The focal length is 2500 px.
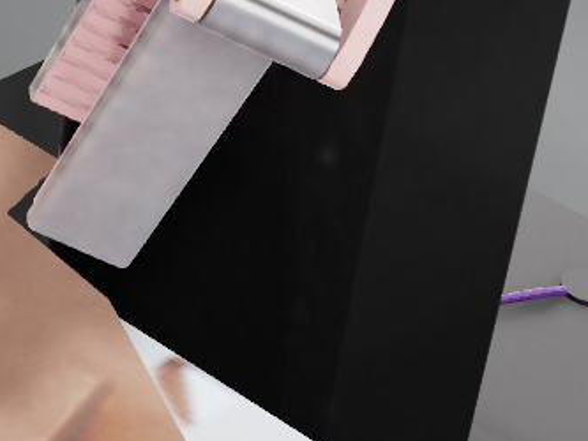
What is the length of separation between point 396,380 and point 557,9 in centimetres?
15.5

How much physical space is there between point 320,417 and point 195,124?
50.0 centimetres

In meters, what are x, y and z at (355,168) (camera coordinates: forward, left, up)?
(0.863, -0.021, 0.018)

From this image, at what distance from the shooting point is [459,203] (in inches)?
36.80

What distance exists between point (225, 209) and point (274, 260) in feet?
0.087

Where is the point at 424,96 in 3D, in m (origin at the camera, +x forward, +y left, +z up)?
(0.871, -0.046, 0.043)

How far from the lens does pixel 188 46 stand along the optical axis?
42.4 centimetres

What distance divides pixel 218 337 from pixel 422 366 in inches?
3.62

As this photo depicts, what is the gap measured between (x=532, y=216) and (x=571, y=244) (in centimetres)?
2.8

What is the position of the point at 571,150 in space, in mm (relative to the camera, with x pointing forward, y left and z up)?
(1947, -215, 54)

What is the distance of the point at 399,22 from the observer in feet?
2.733

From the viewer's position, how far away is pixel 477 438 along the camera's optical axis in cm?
107.6

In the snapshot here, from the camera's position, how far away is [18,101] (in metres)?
1.269

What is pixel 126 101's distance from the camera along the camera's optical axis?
43.0 centimetres

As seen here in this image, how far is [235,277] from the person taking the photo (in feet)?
2.990

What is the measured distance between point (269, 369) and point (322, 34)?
523mm

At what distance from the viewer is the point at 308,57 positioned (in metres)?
0.402

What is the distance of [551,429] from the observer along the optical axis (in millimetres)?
1109
